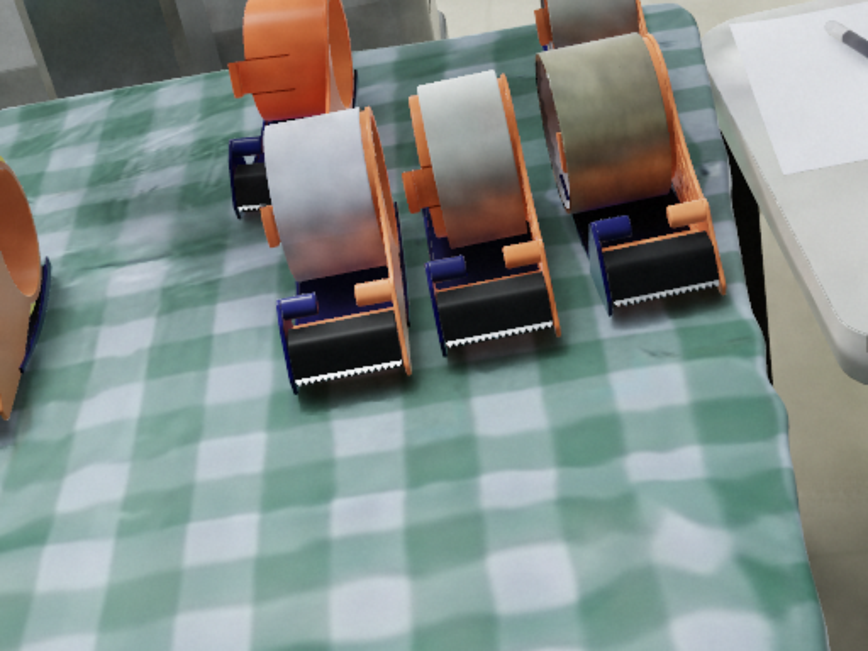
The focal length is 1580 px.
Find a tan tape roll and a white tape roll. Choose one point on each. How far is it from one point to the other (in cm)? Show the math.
Tan tape roll: pixel (629, 153), depth ≈ 77.7 cm
White tape roll: pixel (314, 209), depth ≈ 77.1 cm
Gap across the image ≈ 15.7 cm
Depth gap = 77.7 − 77.1 = 0.6 cm
Straight-line distance = √(gap across the image² + depth gap²) = √(15.7² + 0.6²) = 15.7 cm
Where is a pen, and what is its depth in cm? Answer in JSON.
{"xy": [838, 34], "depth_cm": 99.7}
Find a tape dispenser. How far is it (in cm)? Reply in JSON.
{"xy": [350, 321], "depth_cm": 74.0}
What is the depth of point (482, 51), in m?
1.022
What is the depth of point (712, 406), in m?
0.687
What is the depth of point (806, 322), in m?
1.455
